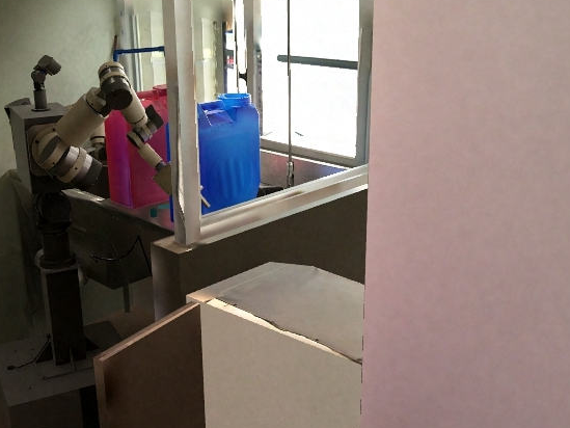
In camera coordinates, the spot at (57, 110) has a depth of 2.53 m.
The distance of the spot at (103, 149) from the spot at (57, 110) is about 0.46 m.
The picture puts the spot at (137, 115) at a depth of 2.23 m.
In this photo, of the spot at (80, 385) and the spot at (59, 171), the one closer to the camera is the spot at (59, 171).
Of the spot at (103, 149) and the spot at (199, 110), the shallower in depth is the spot at (199, 110).
